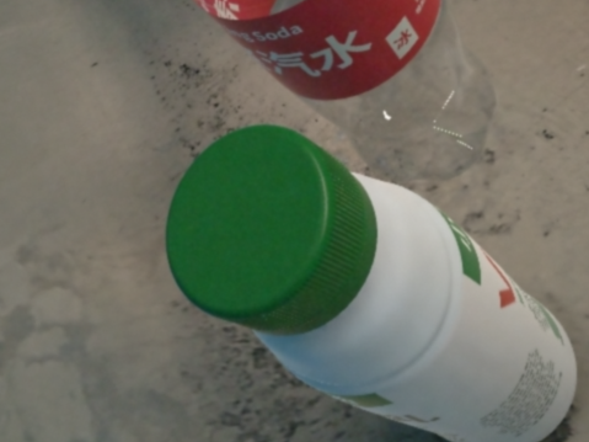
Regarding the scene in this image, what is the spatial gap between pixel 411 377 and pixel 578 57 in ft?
0.72

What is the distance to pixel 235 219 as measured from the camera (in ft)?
0.47

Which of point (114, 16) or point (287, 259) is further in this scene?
point (114, 16)

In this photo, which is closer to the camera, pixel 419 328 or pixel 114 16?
pixel 419 328

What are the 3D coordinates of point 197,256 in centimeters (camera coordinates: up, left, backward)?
(-0.7, 1.9, -14.6)

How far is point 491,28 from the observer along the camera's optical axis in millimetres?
361

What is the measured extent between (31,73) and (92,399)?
0.25 m

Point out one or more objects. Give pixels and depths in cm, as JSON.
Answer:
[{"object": "green bottle cap", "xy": [257, 250], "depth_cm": 13.8}, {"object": "white bottle", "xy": [416, 321], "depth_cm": 16.5}, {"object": "clear bottle", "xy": [408, 108], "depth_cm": 27.5}]

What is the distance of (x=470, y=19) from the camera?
36.8cm

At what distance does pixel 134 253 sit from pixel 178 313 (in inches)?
2.02

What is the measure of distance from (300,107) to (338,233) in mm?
270

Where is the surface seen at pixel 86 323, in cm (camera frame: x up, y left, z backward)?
(-5.9, 12.0, -42.1)

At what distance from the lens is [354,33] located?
228 mm

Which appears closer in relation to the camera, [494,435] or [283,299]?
[283,299]

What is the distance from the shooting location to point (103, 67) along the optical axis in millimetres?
485

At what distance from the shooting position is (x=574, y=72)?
0.34 m

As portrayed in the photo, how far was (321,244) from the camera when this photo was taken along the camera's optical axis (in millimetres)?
133

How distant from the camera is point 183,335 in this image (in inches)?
15.22
